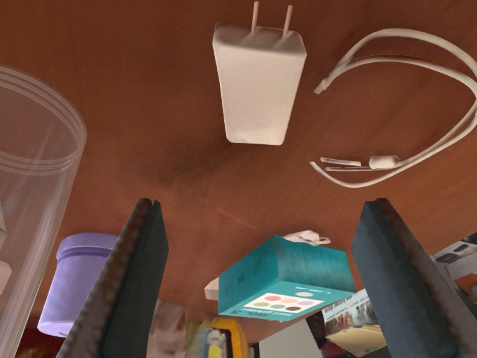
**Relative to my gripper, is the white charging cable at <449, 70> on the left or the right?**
right

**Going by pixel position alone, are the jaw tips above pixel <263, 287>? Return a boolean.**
true

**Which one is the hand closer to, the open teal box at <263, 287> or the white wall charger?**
the white wall charger

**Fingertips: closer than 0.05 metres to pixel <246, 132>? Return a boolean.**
false

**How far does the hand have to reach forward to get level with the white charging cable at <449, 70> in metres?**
about 0.081 metres

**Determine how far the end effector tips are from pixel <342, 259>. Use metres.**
about 0.263 metres

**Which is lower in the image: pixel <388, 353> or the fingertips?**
pixel <388, 353>

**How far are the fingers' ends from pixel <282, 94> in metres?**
about 0.069 metres

